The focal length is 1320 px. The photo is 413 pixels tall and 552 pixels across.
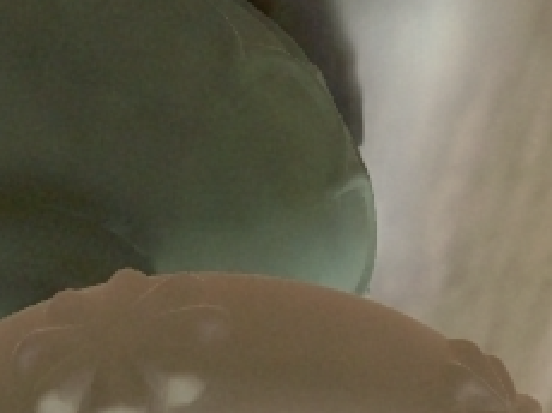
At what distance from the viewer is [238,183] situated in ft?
0.384

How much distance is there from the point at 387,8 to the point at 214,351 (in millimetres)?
59

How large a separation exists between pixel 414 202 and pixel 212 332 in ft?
0.225

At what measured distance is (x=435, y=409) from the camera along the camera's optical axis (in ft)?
0.256

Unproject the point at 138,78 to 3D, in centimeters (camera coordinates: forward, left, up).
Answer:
(11.0, 1.2, 1.1)

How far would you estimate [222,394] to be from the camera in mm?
74

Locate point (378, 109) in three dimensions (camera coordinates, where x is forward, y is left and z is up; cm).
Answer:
(13.4, -1.0, 1.0)

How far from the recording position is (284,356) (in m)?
0.076

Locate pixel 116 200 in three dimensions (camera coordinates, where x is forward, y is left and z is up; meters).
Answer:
(0.117, 0.014, 0.001)

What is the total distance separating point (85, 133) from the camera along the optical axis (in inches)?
4.44

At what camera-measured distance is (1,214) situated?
4.58 inches

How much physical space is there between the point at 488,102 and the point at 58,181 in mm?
45

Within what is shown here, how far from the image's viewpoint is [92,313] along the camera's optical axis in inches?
3.08

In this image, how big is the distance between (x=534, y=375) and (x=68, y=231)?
6.8 cm

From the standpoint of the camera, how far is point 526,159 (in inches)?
5.44

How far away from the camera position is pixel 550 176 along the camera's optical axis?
0.140 meters

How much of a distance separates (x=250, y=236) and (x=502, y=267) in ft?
0.128
